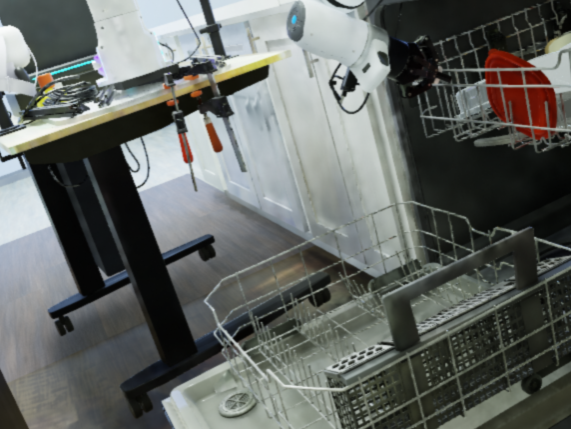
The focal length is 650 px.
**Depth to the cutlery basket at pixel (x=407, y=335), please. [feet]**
3.1

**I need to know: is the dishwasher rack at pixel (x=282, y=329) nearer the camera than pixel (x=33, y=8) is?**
yes

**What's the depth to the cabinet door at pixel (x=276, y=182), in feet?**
7.7

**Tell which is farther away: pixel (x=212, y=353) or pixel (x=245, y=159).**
pixel (x=245, y=159)

